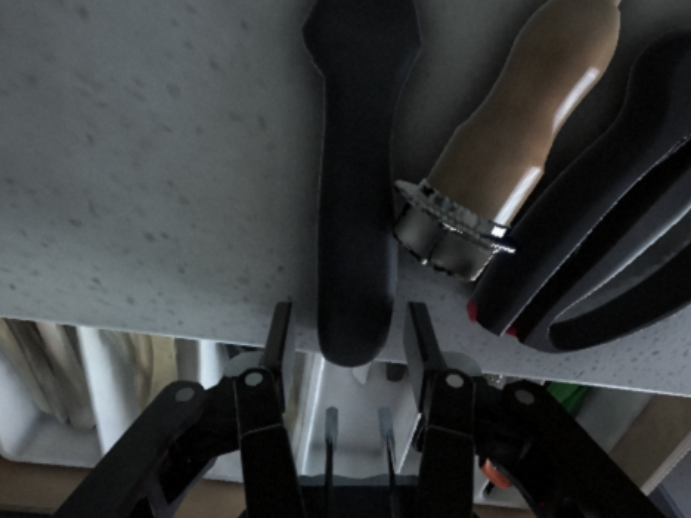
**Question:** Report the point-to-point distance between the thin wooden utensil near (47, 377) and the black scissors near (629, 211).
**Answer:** 456 millimeters

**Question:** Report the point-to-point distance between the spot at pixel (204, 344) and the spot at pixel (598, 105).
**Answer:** 303 millimeters

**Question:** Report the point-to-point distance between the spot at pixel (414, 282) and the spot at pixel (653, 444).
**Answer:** 326 millimeters

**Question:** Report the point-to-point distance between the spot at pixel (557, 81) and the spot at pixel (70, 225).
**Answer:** 169 millimeters

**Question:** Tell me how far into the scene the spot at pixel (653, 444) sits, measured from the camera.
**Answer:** 352 millimeters

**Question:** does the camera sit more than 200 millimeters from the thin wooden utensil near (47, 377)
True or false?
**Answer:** True

